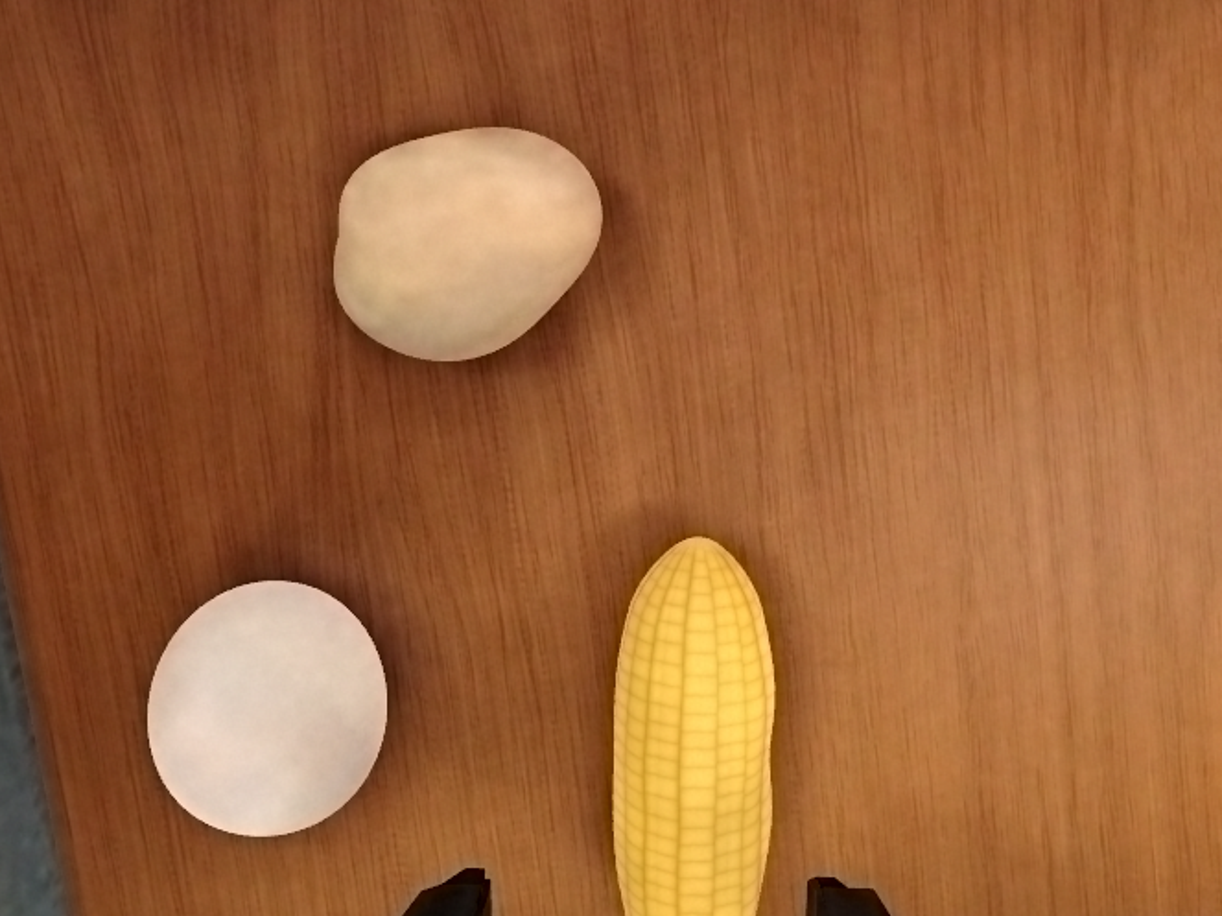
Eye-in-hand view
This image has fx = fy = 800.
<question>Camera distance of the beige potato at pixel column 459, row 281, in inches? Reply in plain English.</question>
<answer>From where the picture was taken, the beige potato at pixel column 459, row 281 is about 5.7 inches away.</answer>
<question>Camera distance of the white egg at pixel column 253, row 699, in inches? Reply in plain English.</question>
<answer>From where the picture was taken, the white egg at pixel column 253, row 699 is about 5.7 inches away.</answer>
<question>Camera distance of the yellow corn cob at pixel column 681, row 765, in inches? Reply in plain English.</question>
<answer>From where the picture was taken, the yellow corn cob at pixel column 681, row 765 is about 5.9 inches away.</answer>
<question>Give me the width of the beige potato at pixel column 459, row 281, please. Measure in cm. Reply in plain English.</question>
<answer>A grasp on the beige potato at pixel column 459, row 281 requires a jaw opening of about 4.7 centimetres.</answer>
